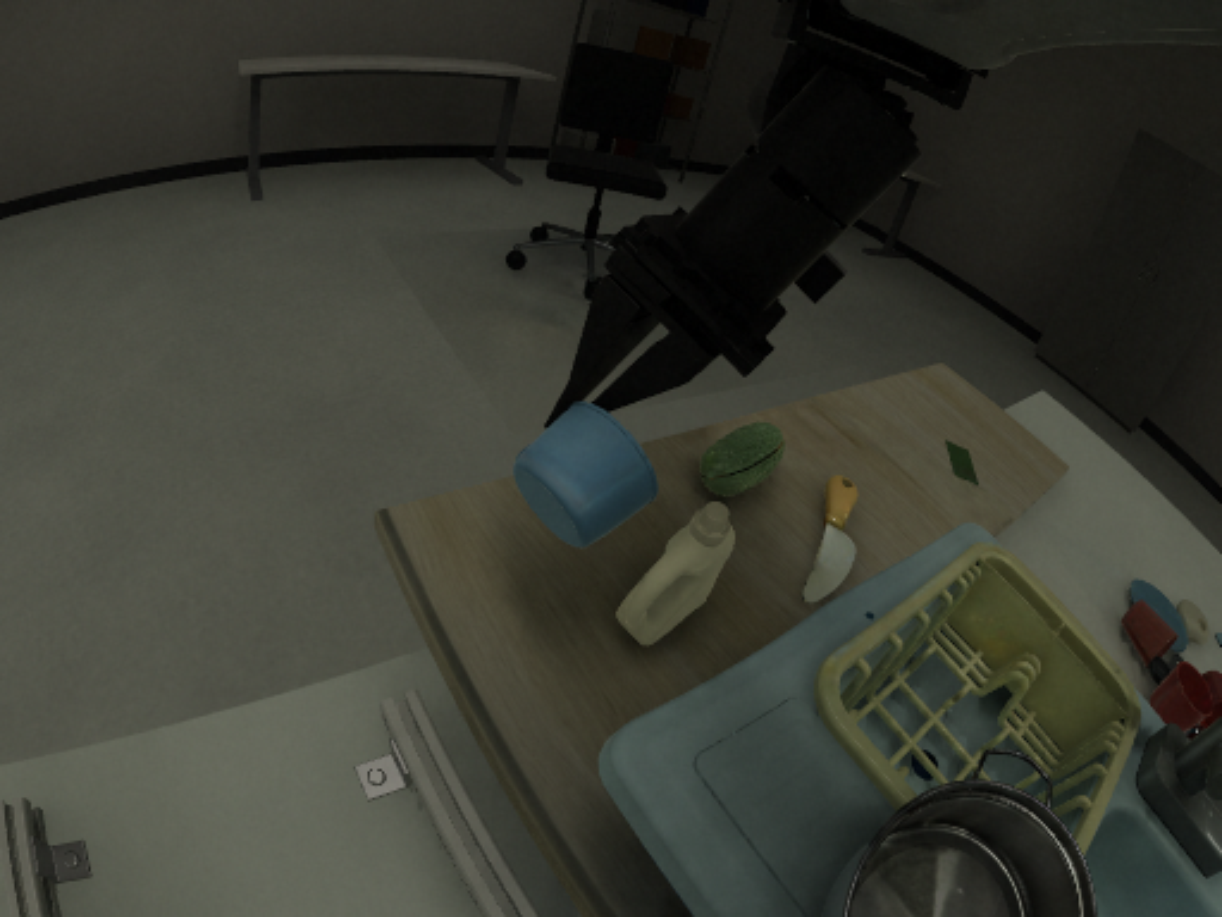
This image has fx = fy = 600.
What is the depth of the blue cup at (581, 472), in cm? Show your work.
True size: about 5.3 cm
Edge pixels: (544, 430), (624, 521)
Size in pixels = sqrt((624 - 544)^2 + (521 - 430)^2) = 121 px
Depth = focal length * true size / size in pixels = 600 * 5.3 / 121 = 26.3 cm
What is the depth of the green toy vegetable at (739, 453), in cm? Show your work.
True size: about 3.9 cm
Edge pixels: (727, 435), (759, 482)
Size in pixels = sqrt((759 - 727)^2 + (482 - 435)^2) = 57 px
Depth = focal length * true size / size in pixels = 600 * 3.9 / 57 = 41.1 cm
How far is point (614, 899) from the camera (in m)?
0.206
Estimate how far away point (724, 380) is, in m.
2.101
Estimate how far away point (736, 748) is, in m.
0.182
